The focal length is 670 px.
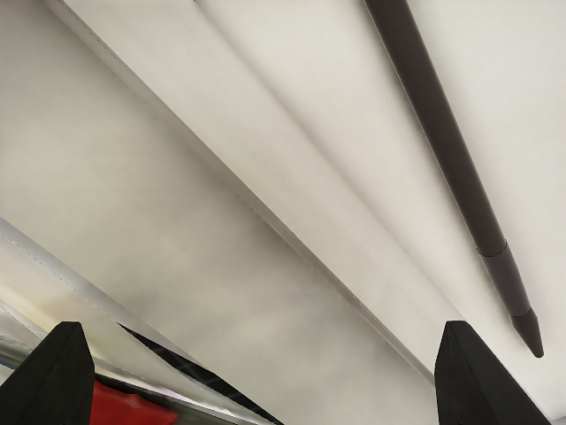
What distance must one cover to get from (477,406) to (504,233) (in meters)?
0.079

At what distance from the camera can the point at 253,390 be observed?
18.6 cm

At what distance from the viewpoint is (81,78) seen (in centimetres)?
12.8

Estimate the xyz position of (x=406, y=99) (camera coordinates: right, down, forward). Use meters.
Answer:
(0.025, -0.023, 0.135)

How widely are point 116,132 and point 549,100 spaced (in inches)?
3.43

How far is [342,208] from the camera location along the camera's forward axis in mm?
138

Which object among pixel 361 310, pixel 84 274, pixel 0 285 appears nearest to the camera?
pixel 361 310

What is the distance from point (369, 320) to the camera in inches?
5.02

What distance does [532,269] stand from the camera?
168mm

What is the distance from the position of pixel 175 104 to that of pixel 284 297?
0.270ft

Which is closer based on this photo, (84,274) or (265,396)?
(84,274)

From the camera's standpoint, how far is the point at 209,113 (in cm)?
10.6

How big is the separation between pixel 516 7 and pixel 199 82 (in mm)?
59

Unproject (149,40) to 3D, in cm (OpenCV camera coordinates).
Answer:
(-2.0, -2.5, 10.0)

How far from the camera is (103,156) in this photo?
0.454ft

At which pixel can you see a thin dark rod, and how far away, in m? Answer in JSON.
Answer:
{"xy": [403, 53], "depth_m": 0.120}

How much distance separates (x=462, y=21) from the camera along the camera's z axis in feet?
0.405

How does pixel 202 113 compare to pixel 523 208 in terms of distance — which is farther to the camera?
pixel 523 208
